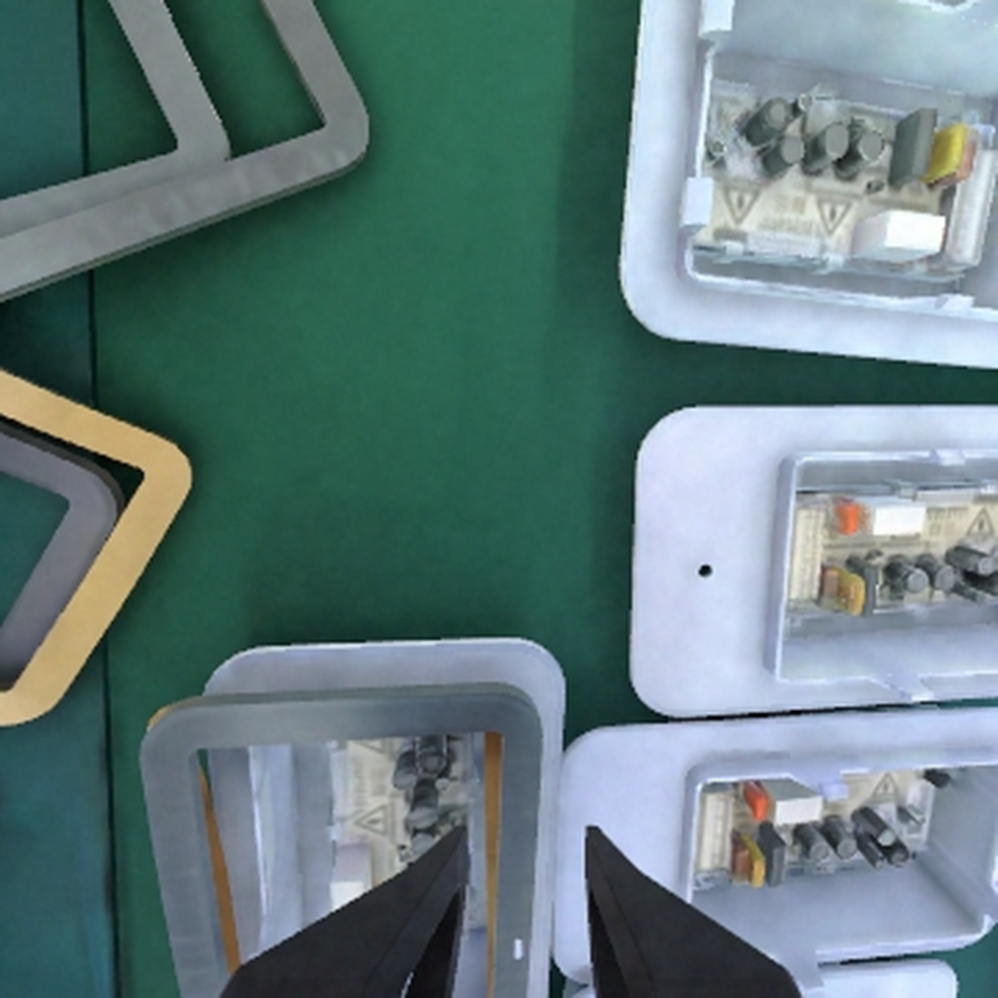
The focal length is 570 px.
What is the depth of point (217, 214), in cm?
15.0
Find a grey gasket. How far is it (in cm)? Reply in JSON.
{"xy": [178, 860], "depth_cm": 14.4}
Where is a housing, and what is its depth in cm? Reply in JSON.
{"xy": [863, 142], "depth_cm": 16.6}
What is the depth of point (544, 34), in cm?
16.7
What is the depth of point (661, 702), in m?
0.189
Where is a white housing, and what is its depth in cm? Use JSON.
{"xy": [905, 611], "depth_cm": 21.5}
